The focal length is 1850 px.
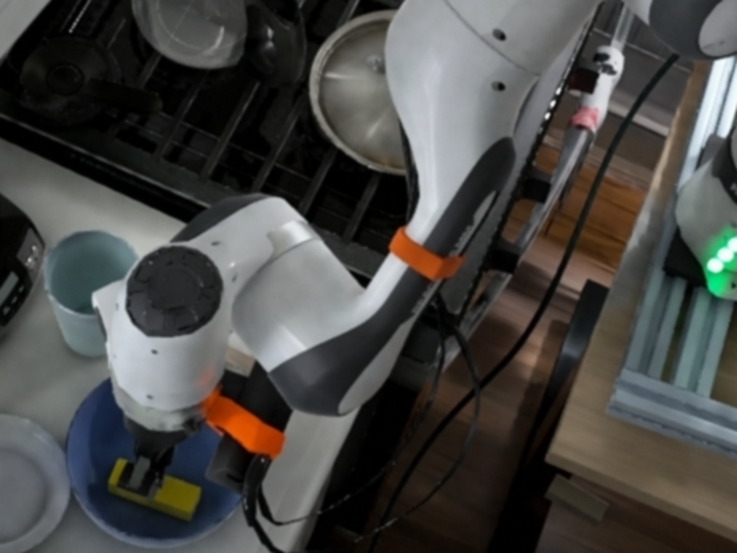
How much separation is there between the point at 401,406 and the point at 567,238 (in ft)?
3.071

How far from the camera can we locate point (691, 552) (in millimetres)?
2721

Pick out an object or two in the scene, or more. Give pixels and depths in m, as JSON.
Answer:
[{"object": "white dish", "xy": [15, 478], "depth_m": 1.698}, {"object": "black lid", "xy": [76, 72], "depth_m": 1.842}]

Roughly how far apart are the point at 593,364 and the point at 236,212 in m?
0.545

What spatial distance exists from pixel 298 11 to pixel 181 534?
0.504 m

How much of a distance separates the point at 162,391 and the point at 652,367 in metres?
0.611

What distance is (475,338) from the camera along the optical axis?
282.6 cm

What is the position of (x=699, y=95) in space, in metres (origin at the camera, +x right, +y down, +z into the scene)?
(0.363, -0.199, 2.013)

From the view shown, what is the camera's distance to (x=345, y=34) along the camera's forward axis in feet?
6.250

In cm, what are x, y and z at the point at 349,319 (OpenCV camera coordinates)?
(-1.4, 3.1, 135.3)

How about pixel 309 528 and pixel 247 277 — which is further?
pixel 309 528

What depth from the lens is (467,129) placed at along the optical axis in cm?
130.2

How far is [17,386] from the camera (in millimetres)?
1739

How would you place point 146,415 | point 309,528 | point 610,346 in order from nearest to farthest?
point 146,415, point 610,346, point 309,528

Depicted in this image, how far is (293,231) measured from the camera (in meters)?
1.390

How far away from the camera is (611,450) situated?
181.7 centimetres

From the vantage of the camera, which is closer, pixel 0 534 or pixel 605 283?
pixel 0 534

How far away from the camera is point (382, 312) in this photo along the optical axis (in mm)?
1345
